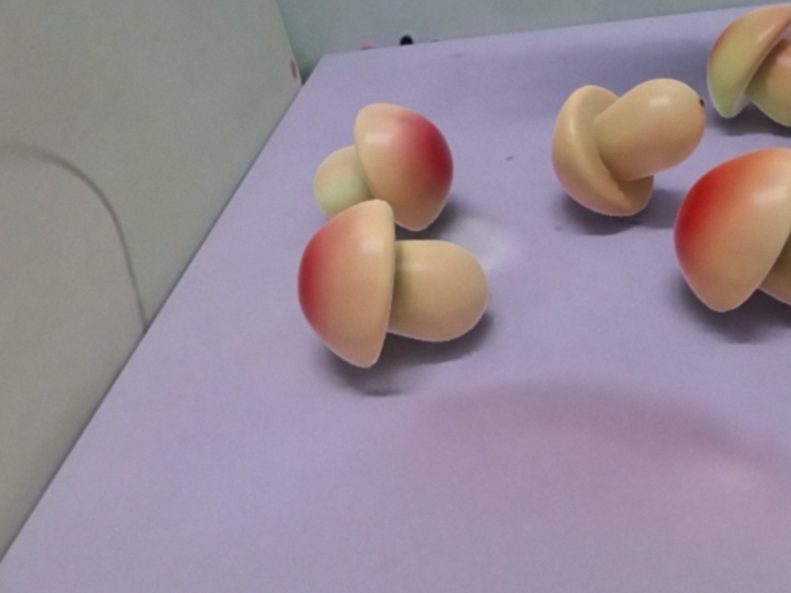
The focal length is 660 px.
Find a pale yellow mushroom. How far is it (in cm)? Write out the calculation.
Location: (630, 128)
Edge pixels: (568, 194), (671, 80)
Apparent size = √((671 - 568)² + (194 - 80)²) = 154 px
Real size ≈ 6.8 cm
Depth = focal length · real size / apparent size = 660 · 6.8 / 154 = 29.1 cm
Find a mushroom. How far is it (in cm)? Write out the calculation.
Location: (749, 220)
Edge pixels: (772, 148), (776, 298)
Apparent size = √((776 - 772)² + (298 - 148)²) = 150 px
Real size ≈ 5.8 cm
Depth = focal length · real size / apparent size = 660 · 5.8 / 150 = 25.5 cm
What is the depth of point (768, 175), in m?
0.24
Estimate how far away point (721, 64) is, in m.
0.38
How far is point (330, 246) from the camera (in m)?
0.24
